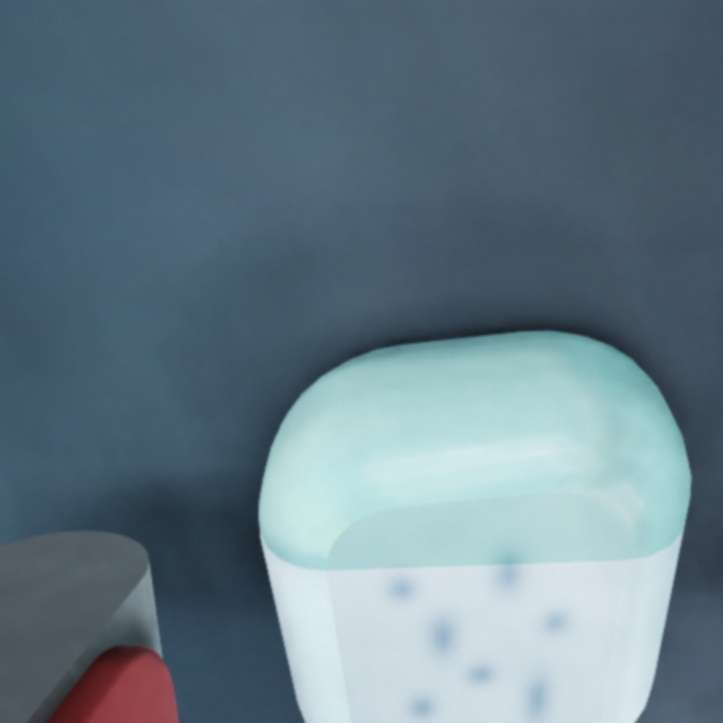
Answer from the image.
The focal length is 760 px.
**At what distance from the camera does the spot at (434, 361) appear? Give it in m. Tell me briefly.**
0.075 meters, roughly.

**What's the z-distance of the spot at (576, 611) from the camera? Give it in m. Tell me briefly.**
Around 0.076 meters.

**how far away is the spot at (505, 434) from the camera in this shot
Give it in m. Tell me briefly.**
Approximately 0.067 meters.

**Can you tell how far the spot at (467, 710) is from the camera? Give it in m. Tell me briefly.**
Roughly 0.085 meters from the viewpoint.

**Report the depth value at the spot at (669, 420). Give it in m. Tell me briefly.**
Looks like 0.071 meters.

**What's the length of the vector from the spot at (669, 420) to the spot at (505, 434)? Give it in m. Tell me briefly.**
Straight line: 0.017 meters.

